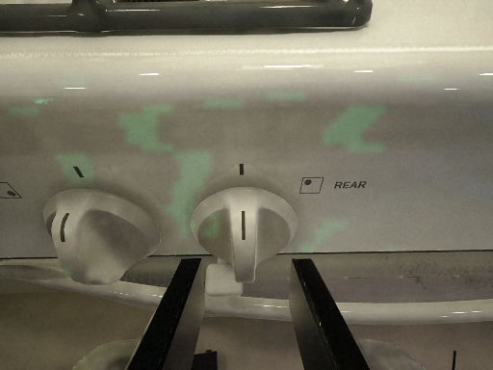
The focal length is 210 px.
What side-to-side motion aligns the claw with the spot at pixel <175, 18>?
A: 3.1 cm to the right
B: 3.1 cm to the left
B
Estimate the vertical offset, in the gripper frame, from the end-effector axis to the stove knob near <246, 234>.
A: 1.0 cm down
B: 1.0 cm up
B
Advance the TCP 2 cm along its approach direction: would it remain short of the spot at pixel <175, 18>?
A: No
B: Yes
B
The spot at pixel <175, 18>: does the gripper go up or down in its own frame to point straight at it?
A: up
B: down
A
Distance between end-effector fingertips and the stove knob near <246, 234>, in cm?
1.7 cm
